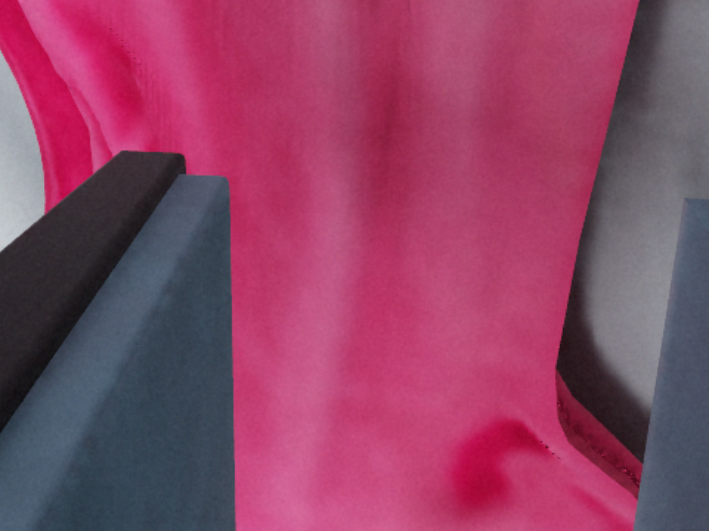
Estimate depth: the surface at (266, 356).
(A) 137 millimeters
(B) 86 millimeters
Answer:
A
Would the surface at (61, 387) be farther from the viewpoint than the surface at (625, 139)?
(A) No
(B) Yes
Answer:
A
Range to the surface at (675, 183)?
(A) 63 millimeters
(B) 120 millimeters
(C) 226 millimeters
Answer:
B
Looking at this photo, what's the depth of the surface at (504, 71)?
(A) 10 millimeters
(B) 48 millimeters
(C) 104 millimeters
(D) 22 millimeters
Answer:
C
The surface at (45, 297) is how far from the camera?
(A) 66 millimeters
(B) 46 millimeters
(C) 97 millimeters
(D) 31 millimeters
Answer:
B
